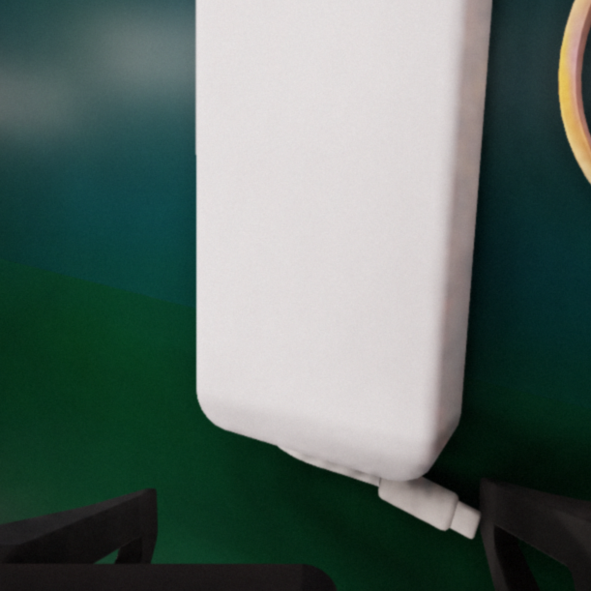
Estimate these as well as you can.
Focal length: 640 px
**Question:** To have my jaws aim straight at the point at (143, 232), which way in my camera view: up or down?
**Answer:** up

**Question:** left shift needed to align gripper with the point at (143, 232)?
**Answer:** yes

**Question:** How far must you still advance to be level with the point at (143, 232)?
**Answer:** 1.9 inches

